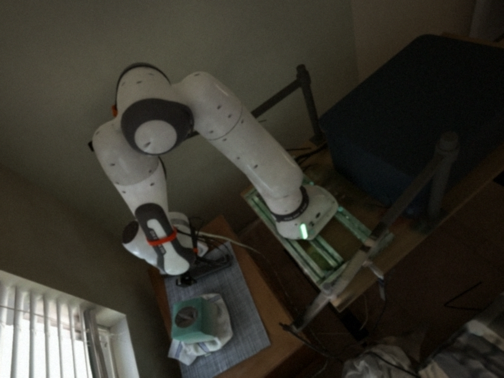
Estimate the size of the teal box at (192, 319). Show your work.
Actual size: about 15.3 cm
Opposite edges: (172, 318), (216, 321)
Size in pixels = sqrt((216 - 172)^2 + (321 - 318)^2) = 44 px
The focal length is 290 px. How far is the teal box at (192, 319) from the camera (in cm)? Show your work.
Distance = focal length * actual size / size in pixels = 290 * 15.3 / 44 = 100.8 cm
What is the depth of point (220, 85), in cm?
55.9
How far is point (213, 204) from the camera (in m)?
1.687
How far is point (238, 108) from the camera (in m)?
0.590
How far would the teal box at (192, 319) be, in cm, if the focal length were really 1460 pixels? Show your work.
Distance = focal length * actual size / size in pixels = 1460 * 15.3 / 44 = 507.7 cm
